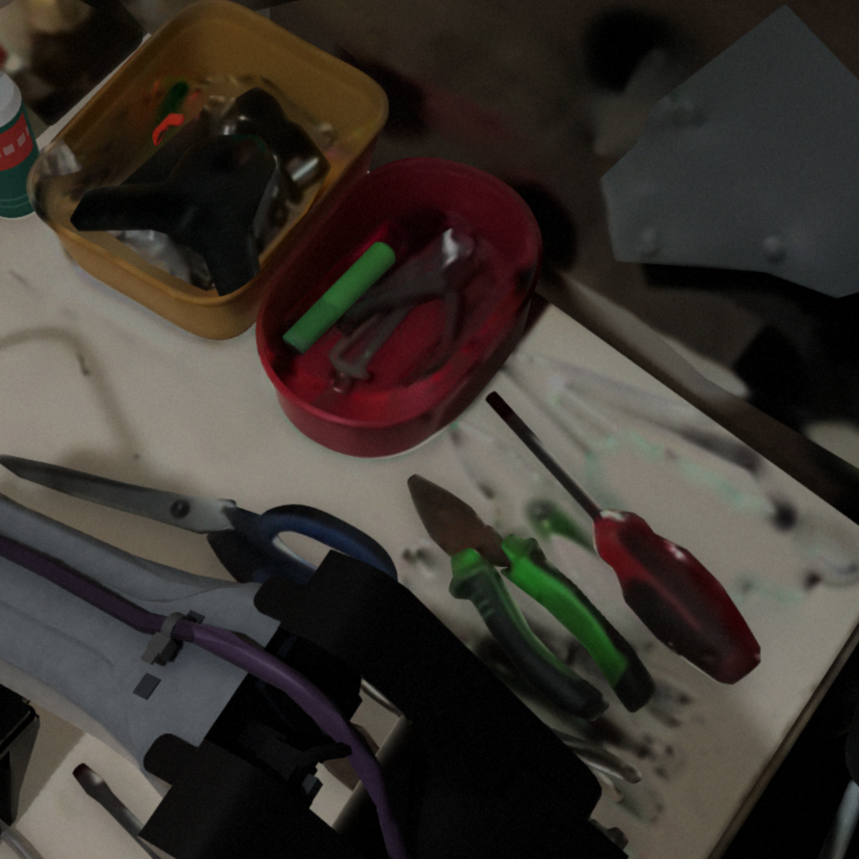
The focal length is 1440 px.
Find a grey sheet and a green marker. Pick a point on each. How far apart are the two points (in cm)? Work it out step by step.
Grey sheet: pixel (705, 155), depth ≈ 89.5 cm
Green marker: pixel (326, 317), depth ≈ 81.8 cm
Difference across the image ≈ 26.1 cm
Depth difference = 89.5 - 81.8 = 7.7 cm
Straight-line distance = √(difference across the image² + depth difference²) = √(26.1² + 7.7²) = 27.2 cm
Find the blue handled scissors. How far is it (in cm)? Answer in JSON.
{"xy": [253, 551], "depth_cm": 76.3}
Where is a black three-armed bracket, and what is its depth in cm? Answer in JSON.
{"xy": [206, 204], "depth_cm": 83.3}
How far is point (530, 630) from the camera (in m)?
0.738
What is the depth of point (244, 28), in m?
0.859
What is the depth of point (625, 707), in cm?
71.9
